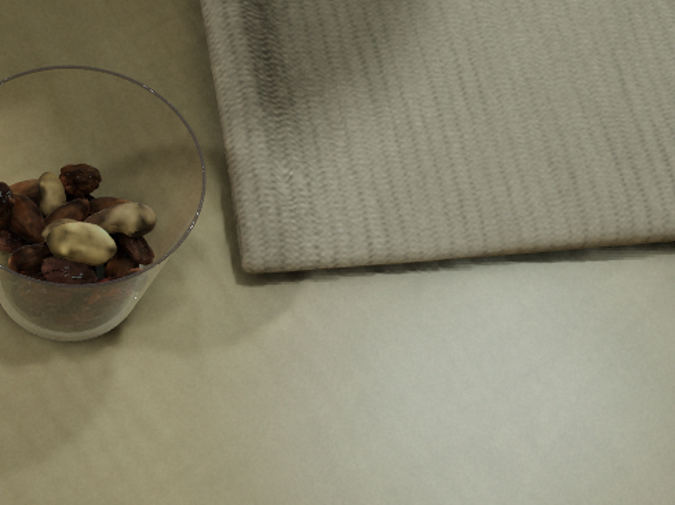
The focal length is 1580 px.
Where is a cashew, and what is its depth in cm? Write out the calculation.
Pixel: (127, 222)
Endpoints: (85, 219), (156, 219)
Apparent size = 156 − 85 = 71 px
Real size ≈ 2.5 cm
Depth = focal length × real size / apparent size = 1580 × 2.5 / 71 = 55.6 cm
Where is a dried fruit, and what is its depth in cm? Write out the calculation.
Pixel: (75, 185)
Endpoints: (60, 179), (101, 179)
Apparent size = 101 − 60 = 41 px
Real size ≈ 1.5 cm
Depth = focal length × real size / apparent size = 1580 × 1.5 / 41 = 57.8 cm
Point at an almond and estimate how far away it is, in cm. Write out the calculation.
Pixel: (28, 215)
Endpoints: (11, 212), (45, 226)
Apparent size = √((45 − 11)² + (226 − 212)²) = 37 px
Real size ≈ 1.3 cm
Depth = focal length × real size / apparent size = 1580 × 1.3 / 37 = 55.5 cm
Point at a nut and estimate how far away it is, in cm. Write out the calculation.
Pixel: (69, 238)
Endpoints: (46, 235), (116, 249)
Apparent size = √((116 − 46)² + (249 − 235)²) = 71 px
Real size ≈ 2.5 cm
Depth = focal length × real size / apparent size = 1580 × 2.5 / 71 = 55.6 cm
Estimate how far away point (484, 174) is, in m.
0.613
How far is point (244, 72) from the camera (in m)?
0.616
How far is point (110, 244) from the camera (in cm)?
54.9
